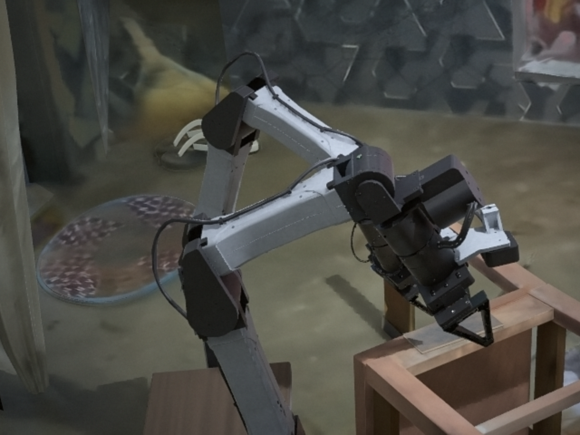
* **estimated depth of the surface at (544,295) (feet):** 7.7
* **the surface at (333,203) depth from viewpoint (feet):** 5.4
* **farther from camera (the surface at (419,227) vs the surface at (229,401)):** surface at (229,401)
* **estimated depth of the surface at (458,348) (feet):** 7.4
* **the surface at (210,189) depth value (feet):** 7.6
